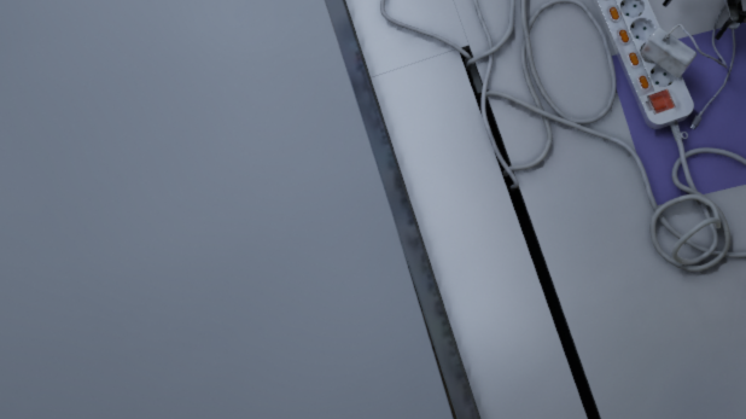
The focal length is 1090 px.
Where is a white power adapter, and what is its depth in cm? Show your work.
Location: (679, 56)
Edge pixels: (647, 40), (687, 68)
Size in pixels = √((687 - 647)² + (68 - 40)²) = 49 px
Real size ≈ 7.5 cm
Distance from the camera = focal length · real size / size in pixels = 1090 · 7.5 / 49 = 166.8 cm
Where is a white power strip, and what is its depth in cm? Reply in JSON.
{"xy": [624, 3], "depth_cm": 181.9}
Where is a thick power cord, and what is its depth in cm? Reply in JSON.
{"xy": [528, 46], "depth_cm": 183.7}
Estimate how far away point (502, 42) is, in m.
1.841
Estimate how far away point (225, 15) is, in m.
1.971
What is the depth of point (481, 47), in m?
1.870
